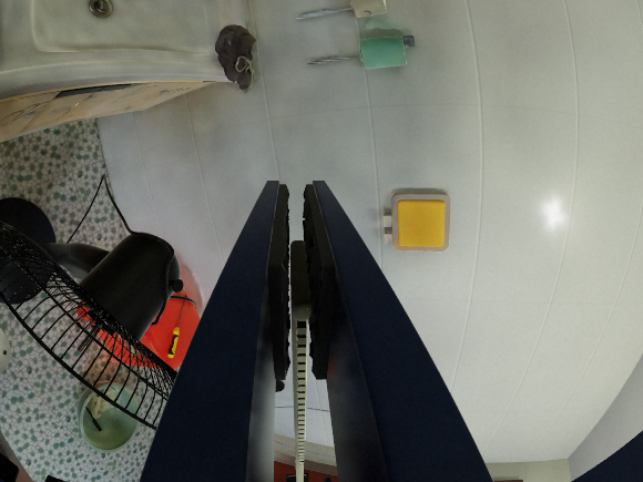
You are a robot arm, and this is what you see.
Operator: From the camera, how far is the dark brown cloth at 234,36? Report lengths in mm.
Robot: Roughly 662 mm.
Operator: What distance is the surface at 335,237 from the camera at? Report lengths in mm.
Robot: Roughly 51 mm.
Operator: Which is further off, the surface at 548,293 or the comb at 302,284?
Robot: The surface at 548,293.
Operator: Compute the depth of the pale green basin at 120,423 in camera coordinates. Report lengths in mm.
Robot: Roughly 1065 mm.
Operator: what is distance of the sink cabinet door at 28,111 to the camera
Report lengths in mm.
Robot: Roughly 381 mm.
